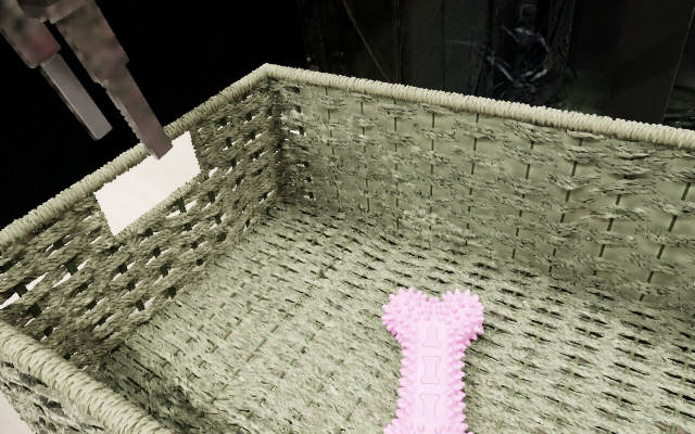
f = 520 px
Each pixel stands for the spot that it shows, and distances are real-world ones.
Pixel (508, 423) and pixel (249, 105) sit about 27.0 cm from each other.
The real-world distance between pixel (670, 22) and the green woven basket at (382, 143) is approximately 116.9 cm.
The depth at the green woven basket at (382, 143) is 36.5 cm.
